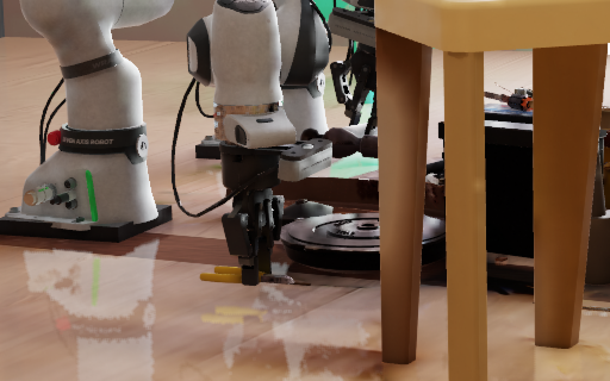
Straight-line distance, the clutch disc at pixel (329, 232) to the yellow handled pliers at pixel (223, 276): 0.24 metres.
The stool at pixel (462, 42) and the spot at (347, 99) are 0.93 metres apart.
Of the stool at pixel (462, 42) and the clutch disc at pixel (329, 232), the shallower in depth is the stool.
In this image, the depth of the yellow handled pliers at pixel (223, 276) is roughly 2.95 metres.
From the viewpoint of this photo, the spot at (582, 141) is 2.61 metres away.
The spot at (529, 245) has a depth from the camera of 3.13 metres.
